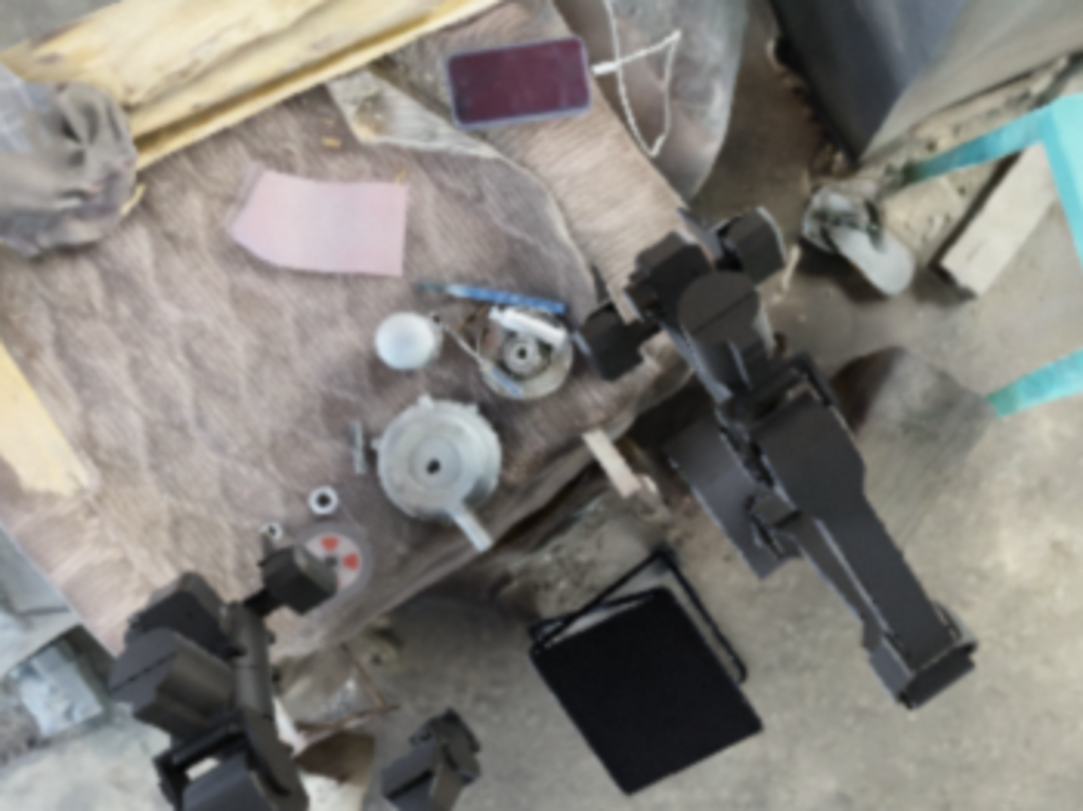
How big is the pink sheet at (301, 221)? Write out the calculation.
Actual size: about 18.5 cm
Edge pixels: (238, 215), (404, 231)
Apparent size = sqrt((404 - 238)^2 + (231 - 215)^2) = 167 px
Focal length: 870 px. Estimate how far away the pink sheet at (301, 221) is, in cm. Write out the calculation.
Depth = focal length * actual size / apparent size = 870 * 18.5 / 167 = 96.4 cm
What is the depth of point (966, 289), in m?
1.47
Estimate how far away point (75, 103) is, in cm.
86.0
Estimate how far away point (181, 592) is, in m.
0.69
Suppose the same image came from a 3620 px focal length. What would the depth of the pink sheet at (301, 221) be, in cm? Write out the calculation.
Depth = focal length * actual size / apparent size = 3620 * 18.5 / 167 = 401.0 cm
